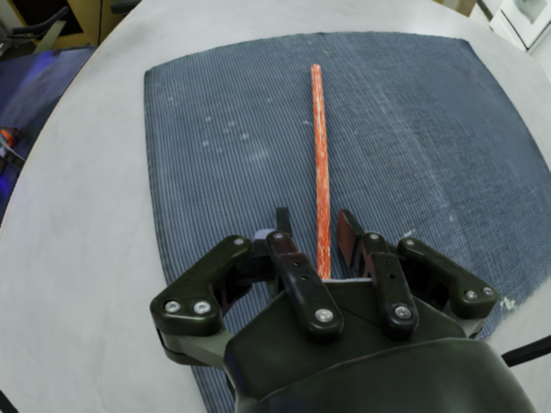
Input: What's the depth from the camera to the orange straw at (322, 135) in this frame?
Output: The depth of the orange straw at (322, 135) is 19.3 centimeters.
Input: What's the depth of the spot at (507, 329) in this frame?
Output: The depth of the spot at (507, 329) is 15.7 centimeters.
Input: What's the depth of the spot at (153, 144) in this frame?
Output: The depth of the spot at (153, 144) is 19.6 centimeters.
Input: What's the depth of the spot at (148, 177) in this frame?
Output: The depth of the spot at (148, 177) is 19.0 centimeters.
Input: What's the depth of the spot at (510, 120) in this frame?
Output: The depth of the spot at (510, 120) is 23.0 centimeters.
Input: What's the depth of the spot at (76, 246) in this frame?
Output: The depth of the spot at (76, 246) is 17.0 centimeters.
